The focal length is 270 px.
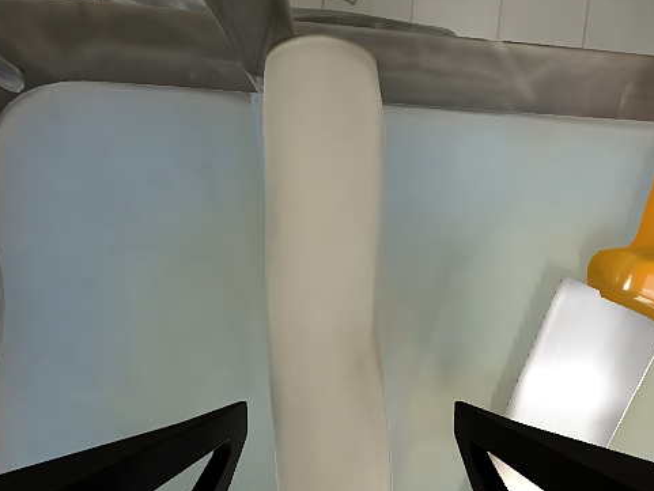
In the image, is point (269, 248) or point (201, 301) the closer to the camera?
point (269, 248)

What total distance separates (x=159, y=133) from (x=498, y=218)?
5.96 inches

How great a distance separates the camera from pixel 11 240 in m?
0.13

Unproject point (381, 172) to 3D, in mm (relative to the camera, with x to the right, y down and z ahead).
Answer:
(18, -23, 83)

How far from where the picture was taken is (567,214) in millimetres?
111

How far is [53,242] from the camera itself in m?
0.13

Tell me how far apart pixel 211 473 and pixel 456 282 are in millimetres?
115

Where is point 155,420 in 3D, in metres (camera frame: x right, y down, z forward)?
(-0.075, 0.079, 0.129)

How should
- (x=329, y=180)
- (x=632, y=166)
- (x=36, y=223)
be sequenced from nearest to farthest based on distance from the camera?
1. (x=329, y=180)
2. (x=632, y=166)
3. (x=36, y=223)

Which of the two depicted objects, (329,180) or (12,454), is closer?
(329,180)

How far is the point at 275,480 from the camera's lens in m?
0.12

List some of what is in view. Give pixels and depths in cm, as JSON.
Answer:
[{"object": "long white radish", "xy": [339, 124], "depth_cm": 7.4}]

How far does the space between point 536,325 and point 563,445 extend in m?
0.07

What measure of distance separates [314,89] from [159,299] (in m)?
0.11

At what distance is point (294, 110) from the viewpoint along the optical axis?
76 mm

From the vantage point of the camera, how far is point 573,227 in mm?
111

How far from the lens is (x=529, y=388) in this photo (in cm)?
10.5

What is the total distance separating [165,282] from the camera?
0.418 ft
